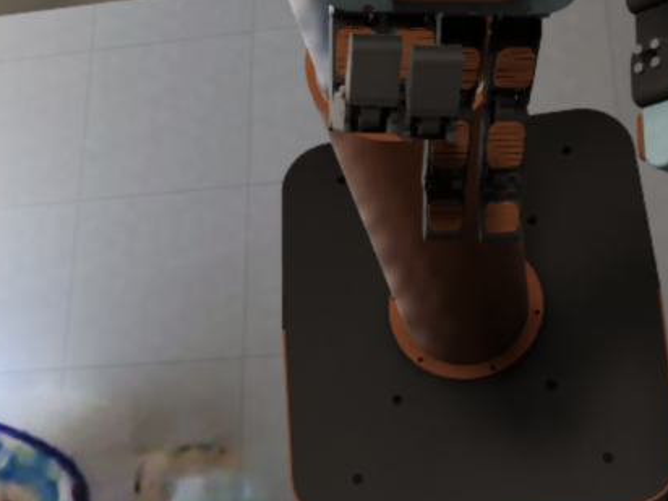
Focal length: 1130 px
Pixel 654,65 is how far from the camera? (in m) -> About 0.41m
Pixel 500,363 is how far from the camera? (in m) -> About 1.37m
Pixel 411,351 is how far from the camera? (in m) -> About 1.40m
